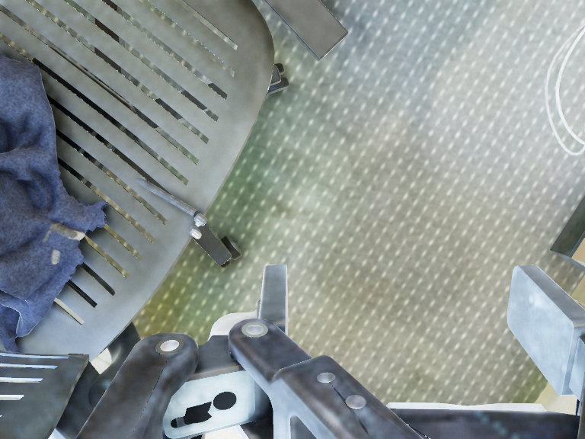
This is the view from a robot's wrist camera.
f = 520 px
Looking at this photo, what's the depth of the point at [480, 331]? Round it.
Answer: Around 1.07 m.
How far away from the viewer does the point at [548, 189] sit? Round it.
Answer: Around 1.04 m.
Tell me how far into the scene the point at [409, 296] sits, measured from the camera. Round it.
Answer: Around 1.05 m.
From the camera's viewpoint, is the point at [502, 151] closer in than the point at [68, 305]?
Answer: No.
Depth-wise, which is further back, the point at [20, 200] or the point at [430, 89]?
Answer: The point at [430, 89].
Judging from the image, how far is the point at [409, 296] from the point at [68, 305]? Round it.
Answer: Around 0.67 m.
